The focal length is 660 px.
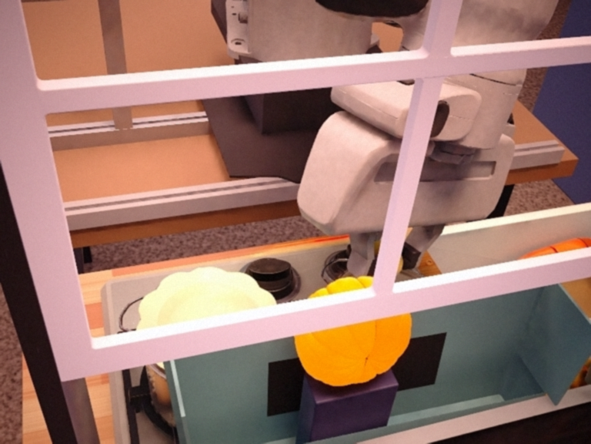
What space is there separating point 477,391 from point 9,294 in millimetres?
347

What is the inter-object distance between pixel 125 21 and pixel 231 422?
776 millimetres

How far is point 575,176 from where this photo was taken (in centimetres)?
161.0

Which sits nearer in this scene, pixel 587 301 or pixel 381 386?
pixel 381 386

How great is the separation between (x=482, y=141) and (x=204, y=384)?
9.39 inches

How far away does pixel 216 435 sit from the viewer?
0.41m

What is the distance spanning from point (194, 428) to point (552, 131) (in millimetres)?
1494

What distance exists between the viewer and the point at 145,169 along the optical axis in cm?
73.7

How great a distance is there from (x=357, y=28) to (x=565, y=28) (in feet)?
3.43

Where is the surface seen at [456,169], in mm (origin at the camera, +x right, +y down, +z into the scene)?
(120, -39, 489)

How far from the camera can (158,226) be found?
0.69 meters

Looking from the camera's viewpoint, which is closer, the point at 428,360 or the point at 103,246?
the point at 428,360

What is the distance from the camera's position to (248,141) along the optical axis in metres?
0.75

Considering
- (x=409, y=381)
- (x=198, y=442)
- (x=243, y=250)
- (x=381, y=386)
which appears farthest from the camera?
(x=243, y=250)

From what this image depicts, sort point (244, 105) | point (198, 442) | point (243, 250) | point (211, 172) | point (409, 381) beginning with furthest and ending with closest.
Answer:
1. point (244, 105)
2. point (211, 172)
3. point (243, 250)
4. point (409, 381)
5. point (198, 442)

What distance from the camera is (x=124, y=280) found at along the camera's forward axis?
0.59 metres

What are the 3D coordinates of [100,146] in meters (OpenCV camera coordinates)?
(-0.227, -0.087, 0.763)

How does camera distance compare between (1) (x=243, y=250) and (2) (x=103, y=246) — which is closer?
(1) (x=243, y=250)

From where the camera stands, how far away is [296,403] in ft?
1.38

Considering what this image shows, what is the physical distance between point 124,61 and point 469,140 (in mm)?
420

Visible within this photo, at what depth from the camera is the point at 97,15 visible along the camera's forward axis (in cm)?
102.5

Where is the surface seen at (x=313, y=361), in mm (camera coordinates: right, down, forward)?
(9, 72, 339)

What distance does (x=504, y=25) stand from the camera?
40.6cm
